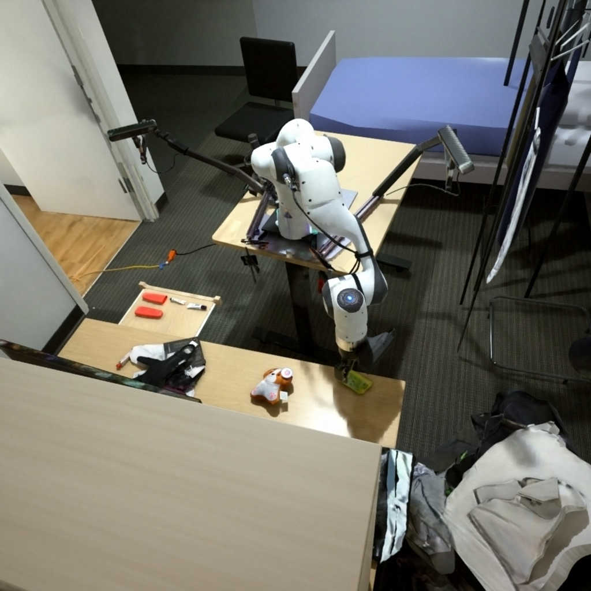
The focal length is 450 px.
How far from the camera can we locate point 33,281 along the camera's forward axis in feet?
7.88

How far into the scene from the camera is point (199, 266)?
9.831ft

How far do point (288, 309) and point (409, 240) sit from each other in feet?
3.10

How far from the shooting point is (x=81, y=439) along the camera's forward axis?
1.867 feet

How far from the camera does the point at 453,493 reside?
1.70 m

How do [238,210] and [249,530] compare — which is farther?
[238,210]

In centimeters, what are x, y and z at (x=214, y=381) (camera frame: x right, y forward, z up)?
(-26.8, 150.1, -28.5)

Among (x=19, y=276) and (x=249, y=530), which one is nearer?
(x=249, y=530)

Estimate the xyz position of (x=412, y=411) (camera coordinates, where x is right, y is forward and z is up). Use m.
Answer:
(0.564, 2.167, -0.559)

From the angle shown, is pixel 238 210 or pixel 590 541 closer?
pixel 590 541

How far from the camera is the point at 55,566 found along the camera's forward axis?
1.558 feet

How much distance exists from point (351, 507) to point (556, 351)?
7.281 feet

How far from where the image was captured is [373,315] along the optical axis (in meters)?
2.58

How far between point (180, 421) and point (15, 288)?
2166mm

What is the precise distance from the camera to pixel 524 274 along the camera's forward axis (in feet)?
8.74

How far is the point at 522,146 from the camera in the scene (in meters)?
1.34

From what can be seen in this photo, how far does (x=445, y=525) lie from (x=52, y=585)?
57.86 inches

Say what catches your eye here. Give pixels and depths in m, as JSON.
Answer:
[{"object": "hanging cloth", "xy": [504, 247], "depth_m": 1.602}, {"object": "black glove", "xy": [165, 366], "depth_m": 1.493}, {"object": "white cloth", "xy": [526, 524], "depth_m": 1.421}]
